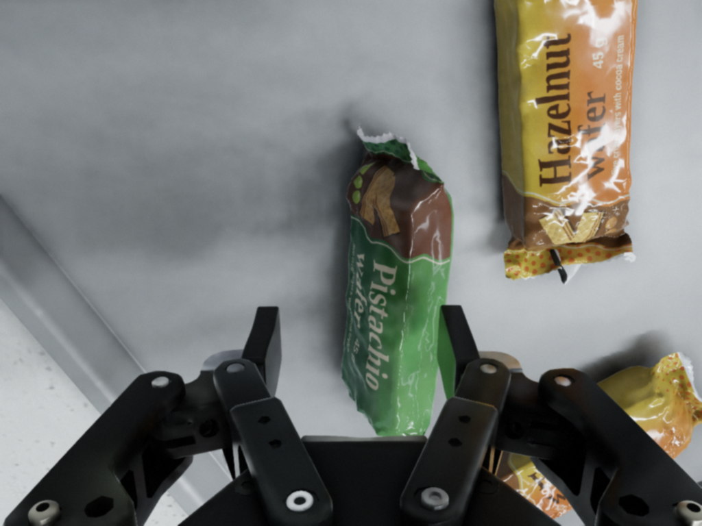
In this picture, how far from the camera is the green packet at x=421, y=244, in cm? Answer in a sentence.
The distance between the camera and the green packet at x=421, y=244 comes out to 21.8 centimetres.
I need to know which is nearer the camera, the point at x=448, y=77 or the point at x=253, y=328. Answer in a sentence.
Comparing the point at x=448, y=77 and the point at x=253, y=328, the smaller distance from the camera belongs to the point at x=253, y=328.
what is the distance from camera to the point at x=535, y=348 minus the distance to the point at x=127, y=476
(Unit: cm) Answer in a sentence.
The difference in camera distance, the point at x=535, y=348 minus the point at x=127, y=476, is 13.3 centimetres.
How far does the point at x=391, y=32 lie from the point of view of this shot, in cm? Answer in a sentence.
The image puts the point at x=391, y=32 at a depth of 22.7 centimetres.
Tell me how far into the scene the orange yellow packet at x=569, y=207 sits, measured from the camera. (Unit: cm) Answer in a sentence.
The distance between the lens and the orange yellow packet at x=569, y=207 is 22.5 centimetres.
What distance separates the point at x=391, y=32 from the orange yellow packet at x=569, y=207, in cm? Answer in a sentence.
The straight-line distance between the point at x=391, y=32 and the orange yellow packet at x=569, y=207 is 8.9 centimetres.
